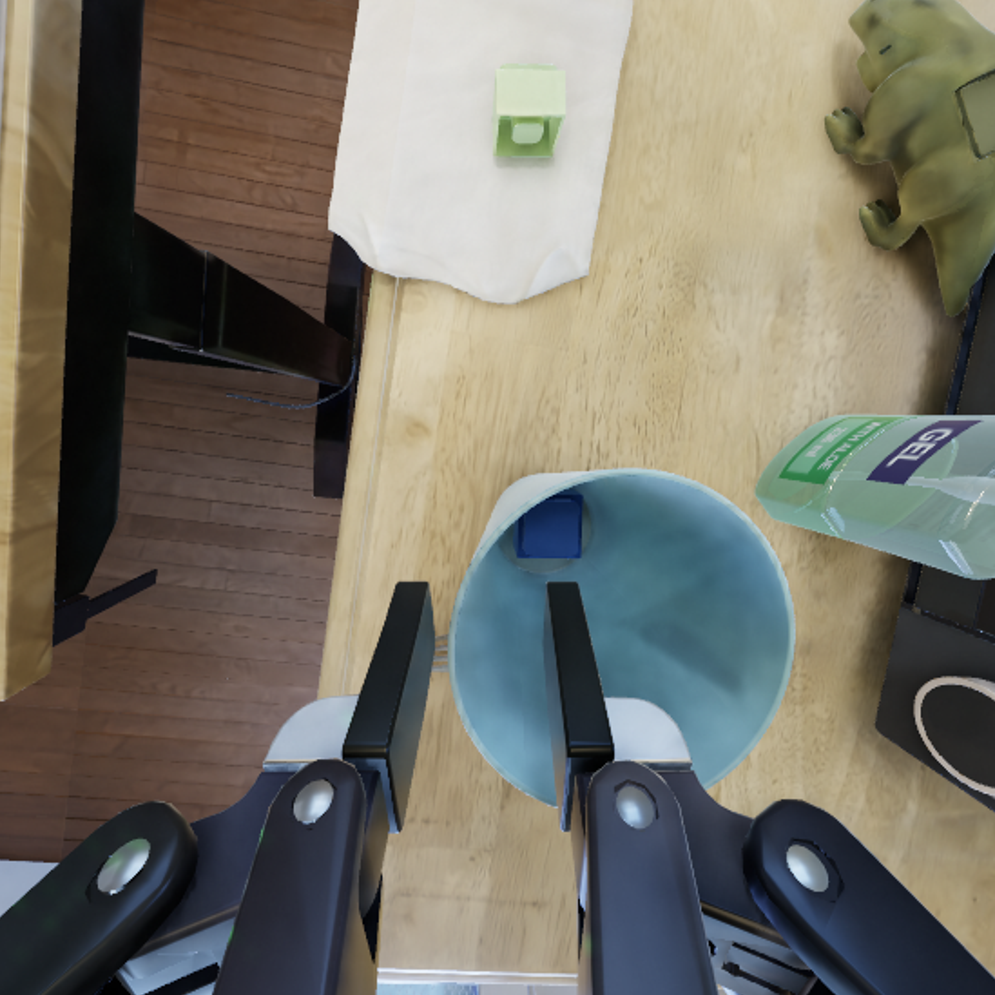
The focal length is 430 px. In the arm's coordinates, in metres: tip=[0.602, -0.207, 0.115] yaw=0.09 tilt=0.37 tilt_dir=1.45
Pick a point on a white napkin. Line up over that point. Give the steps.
White napkin: at (399, 111)
Spot straight below the gripper: (482, 549)
Offset right in the image ≈ -0.037 m
Offset up in the image ≈ 0.198 m
Image right, in the arm's axes = (cos(yaw), sin(yaw)) = (cos(0.09), sin(0.09)) = (0.996, 0.090)
Image up, in the arm's axes = (-sin(yaw), cos(yaw)) = (-0.090, 0.996)
Move = offset right × image right + offset up × image up = -0.037 × (0.996, 0.090) + 0.198 × (-0.090, 0.996) = (-0.055, 0.194) m
Target = tip + move = (0.602, -0.207) + (-0.055, 0.194) = (0.547, -0.013) m
Distance to move = √((-0.055)² + 0.194²) = 0.202 m
Lined up before moving (within 0.02 m)? 0.202 ≥ 0.02, so no
